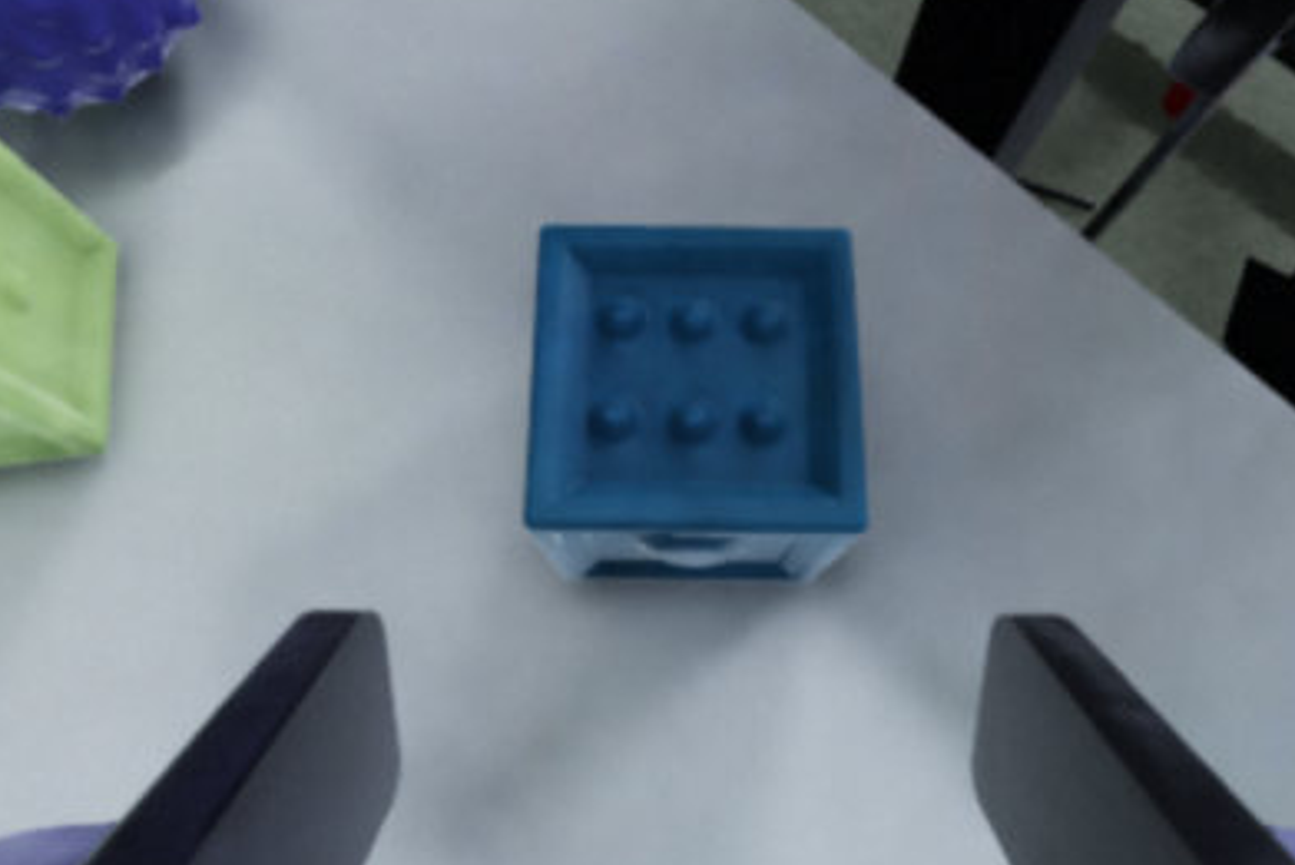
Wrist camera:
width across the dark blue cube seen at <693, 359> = 5.3 centimeters
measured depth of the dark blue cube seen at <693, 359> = 13.8 centimeters
